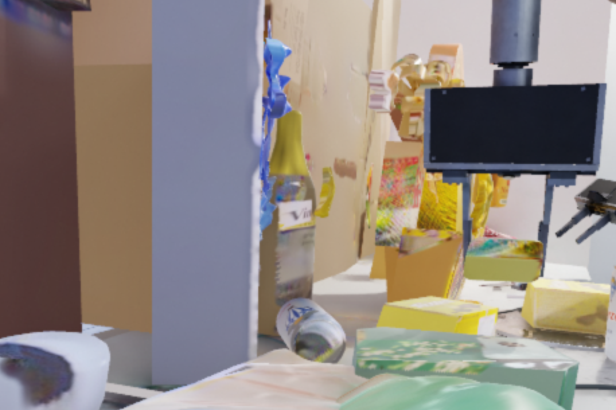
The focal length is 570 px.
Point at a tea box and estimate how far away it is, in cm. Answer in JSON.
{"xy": [491, 264], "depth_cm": 51.9}
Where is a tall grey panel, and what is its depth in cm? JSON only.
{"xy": [202, 66], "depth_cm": 49.7}
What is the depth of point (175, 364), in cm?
52.5
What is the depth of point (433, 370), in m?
0.402
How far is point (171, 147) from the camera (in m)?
0.502
